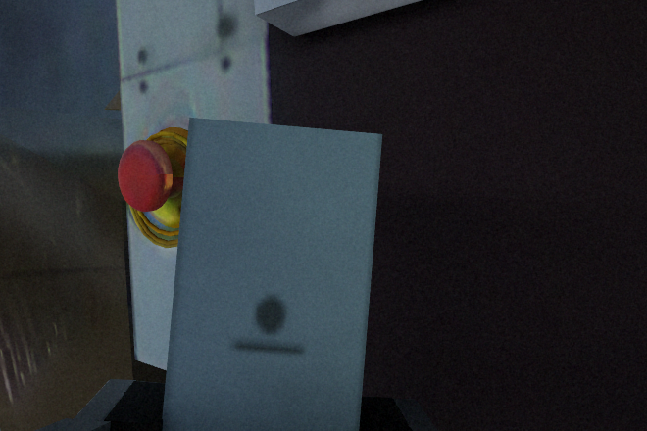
If I want the fingers aimed exactly at the red stop button, how do I shift them without going forward? Roughly is fine. Left 0.08 meters and up 0.07 meters.
How far in the gripper's pointing direction does the red stop button lie beyond the fingertips? Roughly is fine. 0.15 meters.
